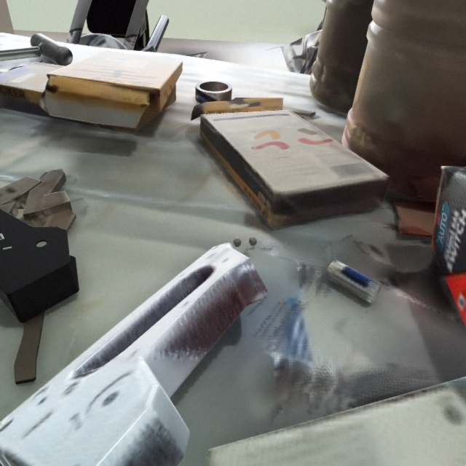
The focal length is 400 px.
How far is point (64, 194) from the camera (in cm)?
30.5
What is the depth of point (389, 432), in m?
0.147
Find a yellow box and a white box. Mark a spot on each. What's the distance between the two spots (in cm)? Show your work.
Yellow box: pixel (116, 74), depth: about 41.3 cm
White box: pixel (306, 162), depth: about 34.1 cm
Difference across the image: about 21.3 cm
Depth difference = 41.3 - 34.1 = 7.2 cm
Distance = sqrt(difference across the image^2 + depth difference^2) = sqrt(21.3^2 + 7.2^2) = 22.5 cm
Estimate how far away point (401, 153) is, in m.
0.335
